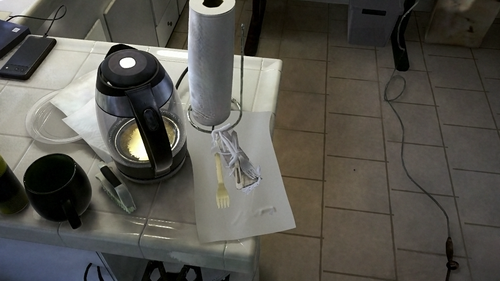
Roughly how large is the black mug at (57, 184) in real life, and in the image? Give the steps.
Physical span ≈ 11.7 cm
Endpoints: (46, 219), (68, 155)
Span in pixels = sqrt((68 - 46)^2 + (219 - 155)^2) = 68 px
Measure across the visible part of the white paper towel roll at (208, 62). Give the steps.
Physical span ≈ 9.1 cm
Endpoints: (188, 62), (233, 63)
Span in pixels = sqrt((233 - 188)^2 + (63 - 62)^2) = 45 px
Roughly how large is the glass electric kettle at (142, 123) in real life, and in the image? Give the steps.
Physical span ≈ 25.6 cm
Endpoints: (122, 44), (156, 178)
Span in pixels = sqrt((156 - 122)^2 + (178 - 44)^2) = 138 px
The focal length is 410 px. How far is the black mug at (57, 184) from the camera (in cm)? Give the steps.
Distance from the camera = focal length * physical span / span in pixels = 410 * 11.7 / 68 = 70.5 cm
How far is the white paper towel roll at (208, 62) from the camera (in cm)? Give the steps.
Distance from the camera = focal length * physical span / span in pixels = 410 * 9.1 / 45 = 82.9 cm
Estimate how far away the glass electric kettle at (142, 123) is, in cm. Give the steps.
Distance from the camera = focal length * physical span / span in pixels = 410 * 25.6 / 138 = 76.1 cm
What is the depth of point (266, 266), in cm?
169.3
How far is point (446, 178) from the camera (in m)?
1.991
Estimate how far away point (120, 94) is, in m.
0.668
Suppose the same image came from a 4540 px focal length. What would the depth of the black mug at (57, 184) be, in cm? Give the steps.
Distance from the camera = focal length * physical span / span in pixels = 4540 * 11.7 / 68 = 781.1 cm
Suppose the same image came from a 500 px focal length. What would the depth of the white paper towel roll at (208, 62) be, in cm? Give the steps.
Distance from the camera = focal length * physical span / span in pixels = 500 * 9.1 / 45 = 101.1 cm
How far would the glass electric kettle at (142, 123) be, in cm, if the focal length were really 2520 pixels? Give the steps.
Distance from the camera = focal length * physical span / span in pixels = 2520 * 25.6 / 138 = 467.5 cm
